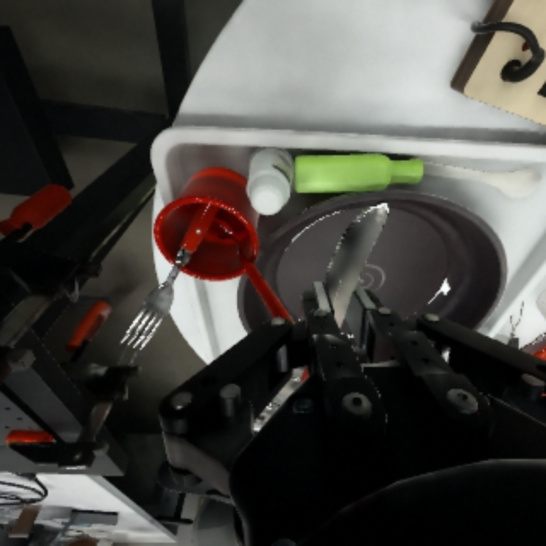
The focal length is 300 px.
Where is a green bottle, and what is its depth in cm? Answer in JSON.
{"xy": [328, 168], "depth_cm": 25.8}
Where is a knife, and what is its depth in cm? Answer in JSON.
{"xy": [336, 282], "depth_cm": 15.0}
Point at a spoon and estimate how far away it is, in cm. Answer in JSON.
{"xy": [522, 185], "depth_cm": 31.0}
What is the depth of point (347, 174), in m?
0.260
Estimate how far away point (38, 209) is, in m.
0.333
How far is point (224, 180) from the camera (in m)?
0.278
